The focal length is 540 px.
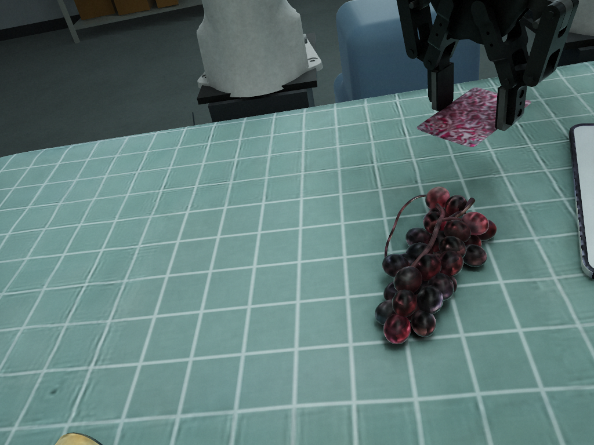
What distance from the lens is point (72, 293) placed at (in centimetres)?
47.8

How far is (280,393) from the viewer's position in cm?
35.9

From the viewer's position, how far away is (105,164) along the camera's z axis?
26.13 inches

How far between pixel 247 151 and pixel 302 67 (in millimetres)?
204

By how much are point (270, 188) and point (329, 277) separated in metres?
0.155

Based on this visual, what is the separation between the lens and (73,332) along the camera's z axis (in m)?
0.438

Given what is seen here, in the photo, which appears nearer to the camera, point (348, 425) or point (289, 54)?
point (348, 425)

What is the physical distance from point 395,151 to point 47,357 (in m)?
0.383

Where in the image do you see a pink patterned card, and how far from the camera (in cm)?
[466,123], 45.0 cm

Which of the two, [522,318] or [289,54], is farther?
[289,54]

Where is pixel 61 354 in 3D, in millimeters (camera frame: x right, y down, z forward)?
(-183, 102, 421)

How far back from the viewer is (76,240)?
0.542 m

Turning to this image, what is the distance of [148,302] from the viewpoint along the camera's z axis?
0.451 meters

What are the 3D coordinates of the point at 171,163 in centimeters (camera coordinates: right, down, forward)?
(-14.7, -6.9, 63.8)

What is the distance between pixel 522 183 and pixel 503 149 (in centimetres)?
6.3

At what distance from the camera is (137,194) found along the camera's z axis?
1.949 ft

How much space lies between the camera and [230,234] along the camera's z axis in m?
0.508
